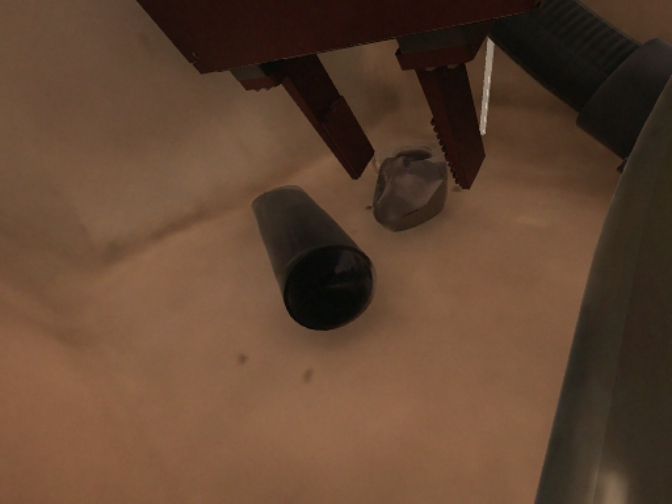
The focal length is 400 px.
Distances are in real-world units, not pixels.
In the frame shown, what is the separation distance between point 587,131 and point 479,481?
0.557 ft

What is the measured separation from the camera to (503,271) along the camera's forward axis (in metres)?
0.18

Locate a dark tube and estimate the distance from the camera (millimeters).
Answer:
(302, 246), 137 millimeters

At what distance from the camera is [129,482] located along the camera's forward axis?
10.8cm

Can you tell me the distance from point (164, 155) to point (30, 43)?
0.231 ft

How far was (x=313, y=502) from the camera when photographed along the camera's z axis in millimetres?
108

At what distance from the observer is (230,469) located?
0.12m

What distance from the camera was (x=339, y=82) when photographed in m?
0.30

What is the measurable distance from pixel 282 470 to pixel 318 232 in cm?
7.6

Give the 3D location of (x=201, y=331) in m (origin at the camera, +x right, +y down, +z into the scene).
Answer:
(-0.056, 0.033, 0.166)

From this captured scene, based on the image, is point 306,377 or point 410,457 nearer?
point 410,457

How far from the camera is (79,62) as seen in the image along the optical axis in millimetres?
184

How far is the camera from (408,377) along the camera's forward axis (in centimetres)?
13.9

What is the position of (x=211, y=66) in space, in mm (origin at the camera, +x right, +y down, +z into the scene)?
(-59, -89, 191)

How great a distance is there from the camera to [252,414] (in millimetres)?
132

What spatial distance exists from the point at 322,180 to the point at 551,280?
0.15 m

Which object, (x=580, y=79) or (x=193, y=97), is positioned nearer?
(x=580, y=79)

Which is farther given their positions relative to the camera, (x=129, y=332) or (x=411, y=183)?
(x=411, y=183)
